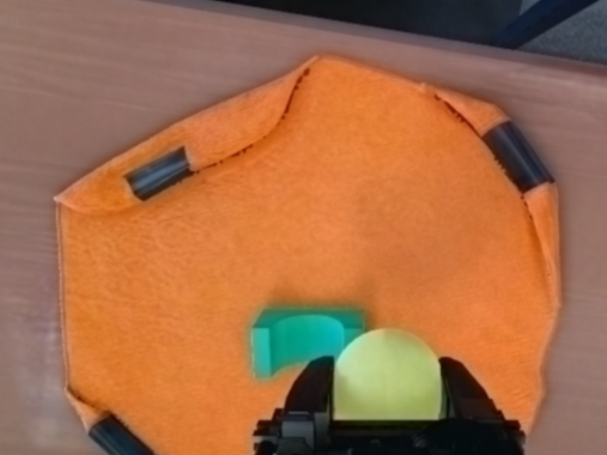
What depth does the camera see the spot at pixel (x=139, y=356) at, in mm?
300
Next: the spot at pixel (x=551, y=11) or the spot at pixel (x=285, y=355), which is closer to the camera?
spot at pixel (x=285, y=355)
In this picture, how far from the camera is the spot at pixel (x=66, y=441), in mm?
322
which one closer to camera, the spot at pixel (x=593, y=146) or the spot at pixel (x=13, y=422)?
spot at pixel (x=593, y=146)
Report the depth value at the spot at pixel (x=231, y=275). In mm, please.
280
